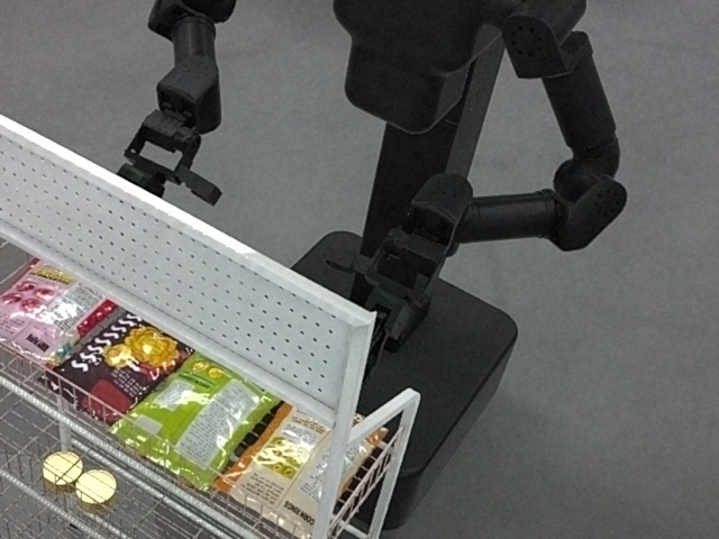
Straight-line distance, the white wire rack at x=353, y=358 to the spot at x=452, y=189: 0.61 meters.
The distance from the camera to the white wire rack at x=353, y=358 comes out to 1.02 meters.
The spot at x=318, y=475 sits 1.40 meters from the camera.
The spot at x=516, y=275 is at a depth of 3.11 meters.
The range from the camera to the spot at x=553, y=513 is 2.50 meters.
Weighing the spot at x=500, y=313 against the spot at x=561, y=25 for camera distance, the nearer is the spot at x=561, y=25.
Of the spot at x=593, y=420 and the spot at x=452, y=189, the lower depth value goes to the spot at x=452, y=189.
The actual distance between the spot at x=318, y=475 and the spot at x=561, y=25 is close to 0.74 meters.
